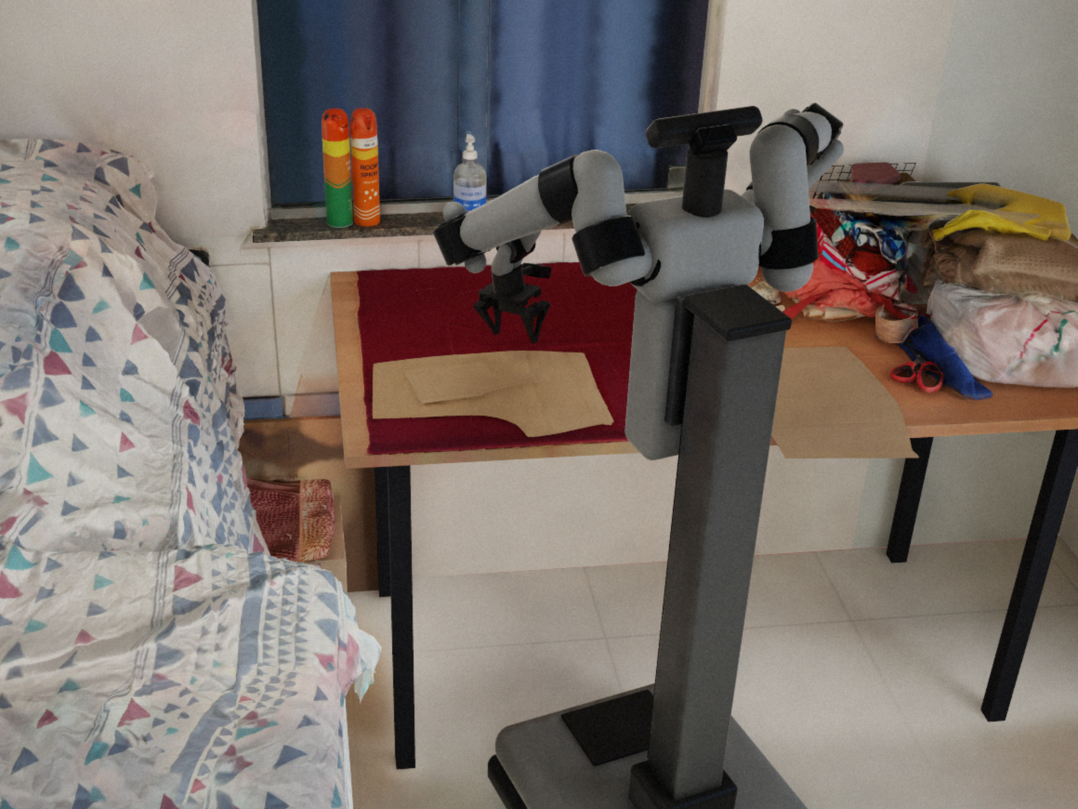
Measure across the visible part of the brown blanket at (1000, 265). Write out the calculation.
Physical size ≈ 11.4 cm
Edge pixels: (998, 293), (1003, 233)
Size in pixels = √((1003 - 998)² + (293 - 233)²) = 60 px
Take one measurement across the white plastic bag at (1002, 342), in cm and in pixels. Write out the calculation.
Physical size ≈ 16.9 cm
Edge pixels: (997, 383), (1009, 294)
Size in pixels = √((1009 - 997)² + (383 - 294)²) = 90 px
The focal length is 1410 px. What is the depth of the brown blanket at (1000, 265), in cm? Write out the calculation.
Distance from the camera = focal length × physical size / size in pixels = 1410 × 11.4 / 60 = 267.9 cm
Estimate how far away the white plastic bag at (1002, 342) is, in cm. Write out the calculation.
Distance from the camera = focal length × physical size / size in pixels = 1410 × 16.9 / 90 = 264.8 cm
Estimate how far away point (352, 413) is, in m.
2.541
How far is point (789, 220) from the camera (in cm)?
213.6
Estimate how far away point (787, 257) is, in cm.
215.6
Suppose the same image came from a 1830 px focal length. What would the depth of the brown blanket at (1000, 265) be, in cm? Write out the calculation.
Distance from the camera = focal length × physical size / size in pixels = 1830 × 11.4 / 60 = 347.7 cm
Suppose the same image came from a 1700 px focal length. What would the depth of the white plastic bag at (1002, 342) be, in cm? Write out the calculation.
Distance from the camera = focal length × physical size / size in pixels = 1700 × 16.9 / 90 = 319.2 cm
